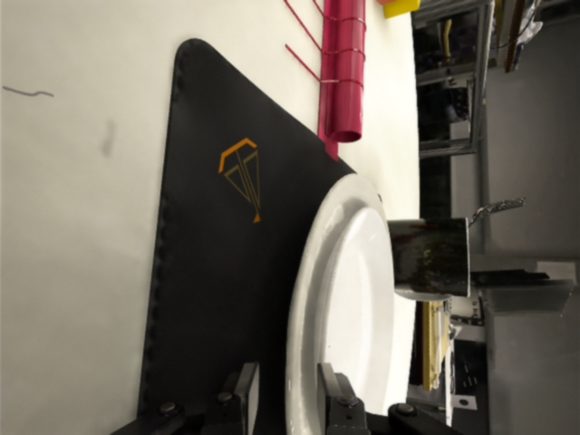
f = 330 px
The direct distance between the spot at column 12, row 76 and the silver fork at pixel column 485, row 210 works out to 42 centimeters.
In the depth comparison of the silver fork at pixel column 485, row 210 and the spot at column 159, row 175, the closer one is the spot at column 159, row 175.
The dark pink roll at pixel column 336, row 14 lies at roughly 29 centimeters from the camera.
